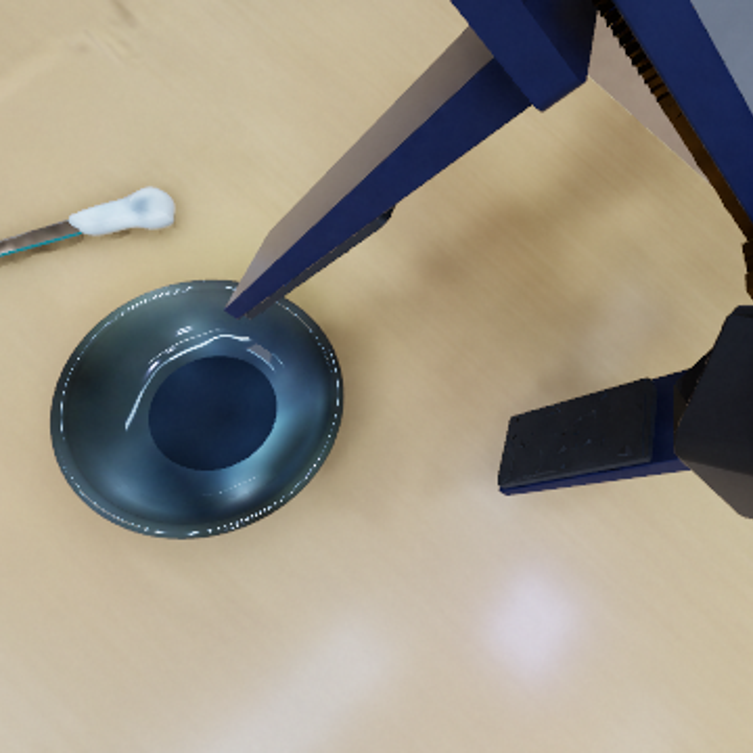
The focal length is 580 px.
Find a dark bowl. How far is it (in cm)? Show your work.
Position in the image: (197, 394)
Endpoints: (197, 280), (197, 539)
Apparent size = 539 − 280 = 259 px
Real size ≈ 9.0 cm
Distance from the camera = focal length × real size ÷ apparent size = 580 × 9.0 ÷ 259 = 20.2 cm
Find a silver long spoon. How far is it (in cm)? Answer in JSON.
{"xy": [153, 212], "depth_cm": 23.8}
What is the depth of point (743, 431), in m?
0.07
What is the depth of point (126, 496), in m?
0.19
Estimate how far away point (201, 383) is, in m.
0.21
